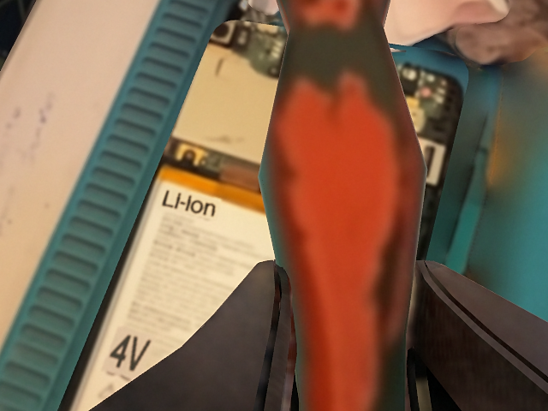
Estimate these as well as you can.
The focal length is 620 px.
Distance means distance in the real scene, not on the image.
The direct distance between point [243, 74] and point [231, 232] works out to 6 cm.
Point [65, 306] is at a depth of 21 cm.
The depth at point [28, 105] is 24 cm.
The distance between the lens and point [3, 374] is 21 cm.
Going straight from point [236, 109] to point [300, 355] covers 16 cm.
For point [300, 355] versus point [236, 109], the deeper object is point [236, 109].
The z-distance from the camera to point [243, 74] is 23 cm.
